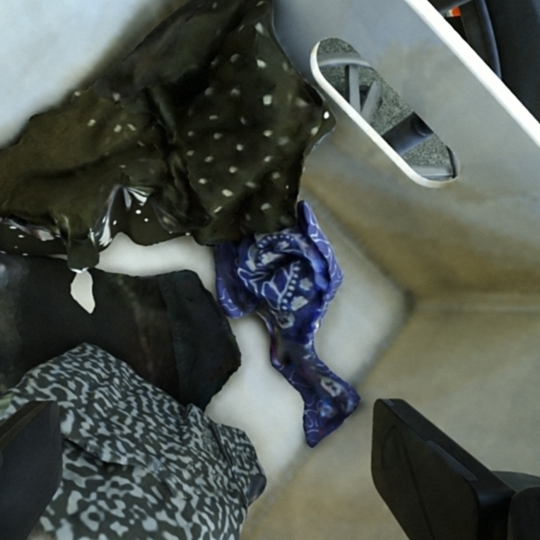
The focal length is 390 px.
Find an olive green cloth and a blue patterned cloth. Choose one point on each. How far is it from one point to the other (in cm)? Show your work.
Olive green cloth: at (135, 153), depth ≈ 24.1 cm
Blue patterned cloth: at (307, 267), depth ≈ 24.7 cm
Offset in the image plane ≈ 12.9 cm
Depth offset = 24.7 - 24.1 = 0.6 cm
Straight-line distance = sqrt(offset in the image plane^2 + depth offset^2) = sqrt(12.9^2 + 0.6^2) = 12.9 cm
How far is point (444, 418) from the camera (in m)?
0.215
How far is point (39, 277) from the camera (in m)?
0.259
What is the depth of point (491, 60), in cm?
29.0
